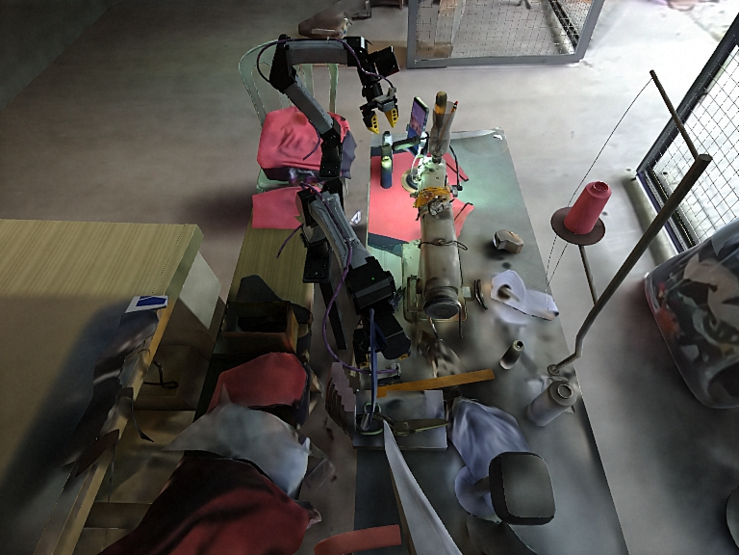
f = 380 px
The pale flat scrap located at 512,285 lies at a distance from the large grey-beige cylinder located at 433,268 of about 31.3 centimeters.
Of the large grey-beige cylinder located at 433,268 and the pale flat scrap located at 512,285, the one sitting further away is the pale flat scrap.
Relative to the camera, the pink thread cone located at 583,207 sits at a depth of 75.0 centimeters.
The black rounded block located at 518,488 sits 59.8 centimeters from the camera.
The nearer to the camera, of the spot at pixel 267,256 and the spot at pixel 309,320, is the spot at pixel 309,320.
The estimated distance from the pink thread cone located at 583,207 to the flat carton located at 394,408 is 59.5 centimeters.
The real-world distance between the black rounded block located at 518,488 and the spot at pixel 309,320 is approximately 94.8 centimeters.
